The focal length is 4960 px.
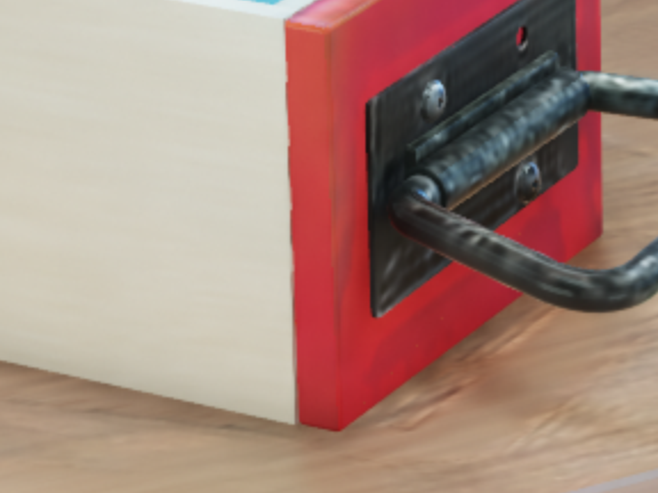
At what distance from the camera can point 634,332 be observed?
1013mm

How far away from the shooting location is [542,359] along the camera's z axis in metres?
1.002

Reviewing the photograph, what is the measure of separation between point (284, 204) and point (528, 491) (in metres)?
0.073

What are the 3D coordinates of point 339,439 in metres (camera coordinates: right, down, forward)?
(0.002, 0.038, 0.969)

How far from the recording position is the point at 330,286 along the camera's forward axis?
3.143ft

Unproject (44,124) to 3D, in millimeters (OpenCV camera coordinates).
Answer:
(-56, -24, 980)

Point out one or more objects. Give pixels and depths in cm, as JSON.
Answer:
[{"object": "red drawer", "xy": [398, 151], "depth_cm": 96.7}]

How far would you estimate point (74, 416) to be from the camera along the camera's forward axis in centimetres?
98.2

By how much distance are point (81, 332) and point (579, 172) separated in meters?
0.118

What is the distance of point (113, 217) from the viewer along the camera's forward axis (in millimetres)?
979

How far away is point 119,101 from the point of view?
3.177 ft

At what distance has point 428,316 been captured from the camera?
994 mm

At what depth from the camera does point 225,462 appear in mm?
960

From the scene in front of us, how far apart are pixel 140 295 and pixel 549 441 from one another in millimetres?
87

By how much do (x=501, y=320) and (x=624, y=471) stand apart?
0.251 ft
